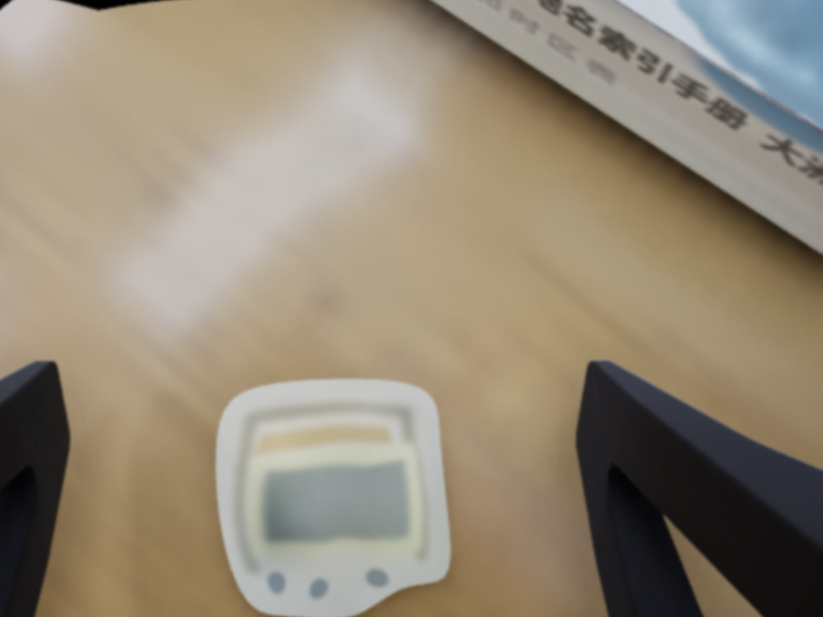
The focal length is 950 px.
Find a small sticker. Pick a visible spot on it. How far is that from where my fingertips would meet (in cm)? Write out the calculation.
Where the fingertips would meet: pixel (322, 399), depth ~ 12.9 cm
Small sticker: pixel (374, 509), depth ~ 14.6 cm
Ahead = object depth - fingertip depth = 14.6 - 12.9 = 1.7 cm
Right of the fingertips ~ 0.8 cm
Down from the fingertips ~ 1.9 cm
Total distance = sqrt(ahead**2 + right**2 + down**2) = sqrt(1.7**2 + 0.8**2 + 1.9**2) = 2.7 cm
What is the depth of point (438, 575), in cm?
14.4
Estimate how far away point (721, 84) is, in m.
0.128
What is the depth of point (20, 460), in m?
0.111
